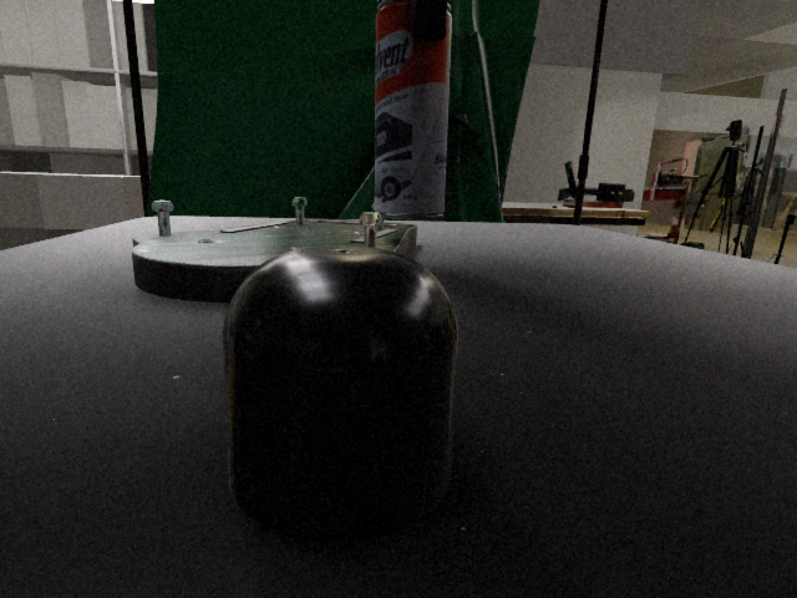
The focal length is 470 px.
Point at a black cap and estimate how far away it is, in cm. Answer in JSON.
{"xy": [379, 323], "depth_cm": 8.3}
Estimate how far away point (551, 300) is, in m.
0.278
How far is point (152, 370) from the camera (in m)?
0.163
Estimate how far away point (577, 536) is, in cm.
9.4
